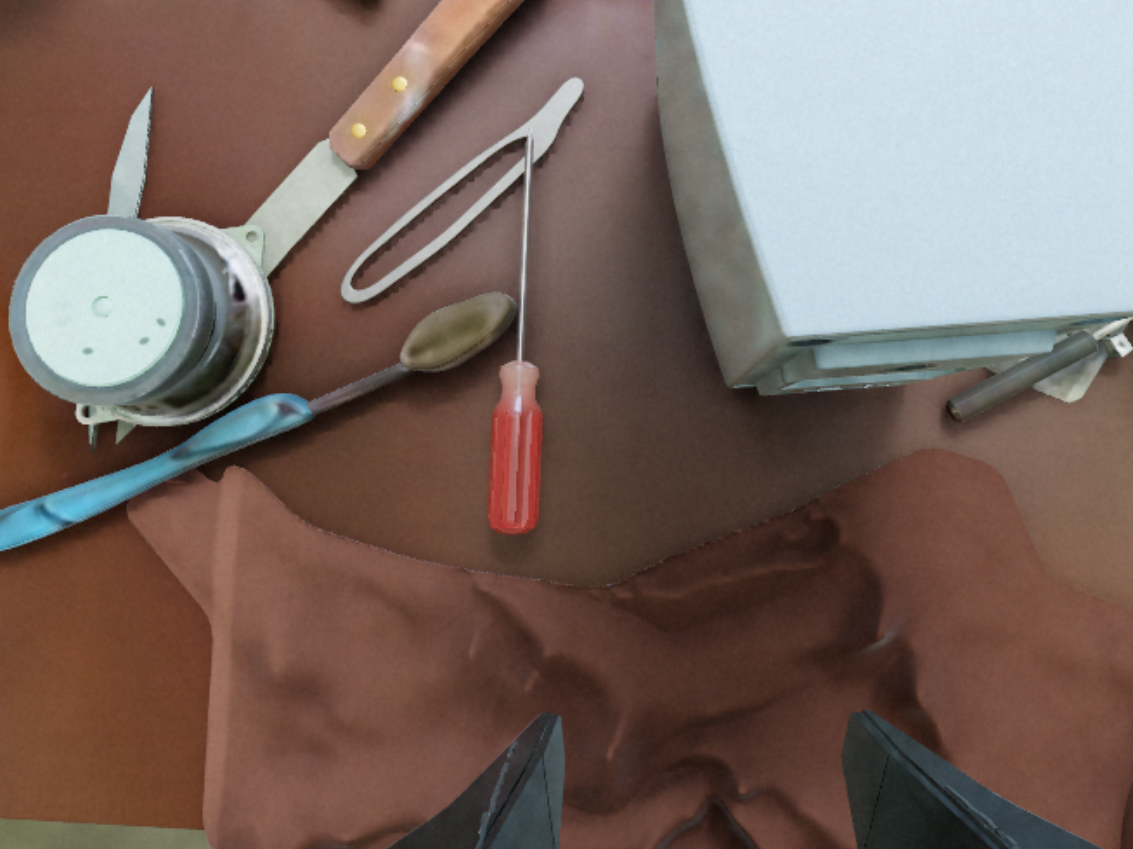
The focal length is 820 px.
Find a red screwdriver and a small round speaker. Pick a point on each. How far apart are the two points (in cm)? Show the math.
Red screwdriver: at (520, 460), depth: about 28.1 cm
Small round speaker: at (77, 330), depth: about 26.1 cm
Offset in the image plane: about 14.5 cm
Depth offset = 28.1 - 26.1 = 2.0 cm
Distance = sqrt(offset in the image plane^2 + depth offset^2) = sqrt(14.5^2 + 2.0^2) = 14.6 cm
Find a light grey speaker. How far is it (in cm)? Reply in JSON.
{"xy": [898, 61], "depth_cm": 14.9}
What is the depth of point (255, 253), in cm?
29.9
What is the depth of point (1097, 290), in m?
0.144
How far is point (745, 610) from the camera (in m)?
0.288
